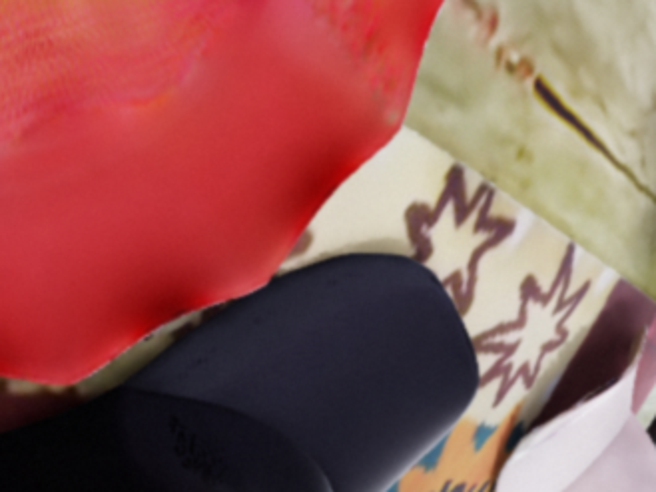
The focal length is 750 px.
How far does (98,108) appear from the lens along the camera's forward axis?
0.553 feet

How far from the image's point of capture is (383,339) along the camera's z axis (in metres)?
0.261

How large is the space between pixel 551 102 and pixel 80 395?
0.218 metres

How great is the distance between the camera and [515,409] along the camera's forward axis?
0.420 m

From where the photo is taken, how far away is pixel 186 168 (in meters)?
0.182

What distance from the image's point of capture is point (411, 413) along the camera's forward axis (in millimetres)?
283

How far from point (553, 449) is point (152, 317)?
33.0cm

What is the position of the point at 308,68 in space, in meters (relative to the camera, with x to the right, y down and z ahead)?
(-0.005, -0.045, 0.188)

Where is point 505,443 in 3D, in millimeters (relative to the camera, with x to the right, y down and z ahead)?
(109, 119, 436)

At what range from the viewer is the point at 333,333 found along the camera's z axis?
24.6cm

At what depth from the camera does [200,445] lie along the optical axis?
20.5 cm

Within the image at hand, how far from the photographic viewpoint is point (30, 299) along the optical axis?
15.8cm

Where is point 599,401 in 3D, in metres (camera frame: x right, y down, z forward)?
(0.161, 0.090, 0.415)

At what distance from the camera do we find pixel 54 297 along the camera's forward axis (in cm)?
16.1
